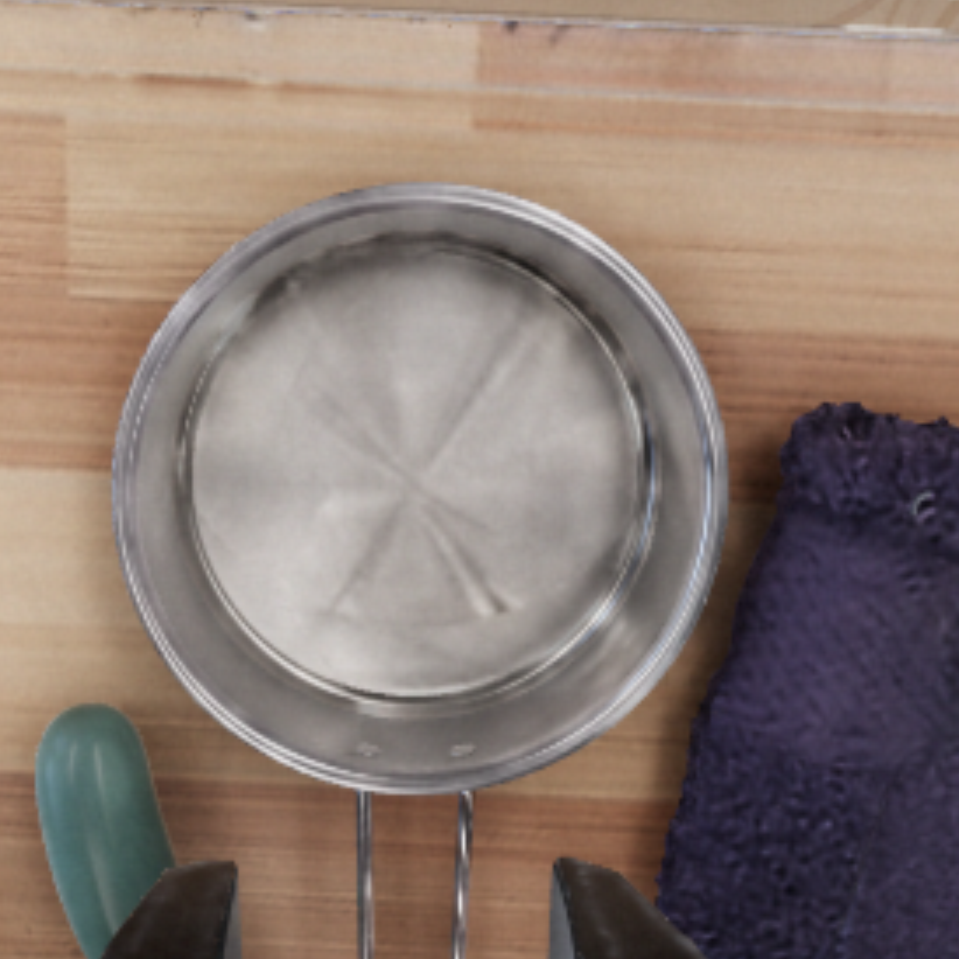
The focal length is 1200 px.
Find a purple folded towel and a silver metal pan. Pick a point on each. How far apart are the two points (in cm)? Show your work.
Purple folded towel: at (890, 684), depth ≈ 21.9 cm
Silver metal pan: at (327, 533), depth ≈ 22.3 cm
Offset across the image ≈ 10.7 cm
Depth offset = 22.3 − 21.9 = 0.4 cm
Total distance = √(offset across the image² + depth offset²) = √(10.7² + 0.4²) = 10.7 cm
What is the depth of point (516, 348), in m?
0.214
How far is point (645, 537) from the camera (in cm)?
22.2
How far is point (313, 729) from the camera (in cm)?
21.5
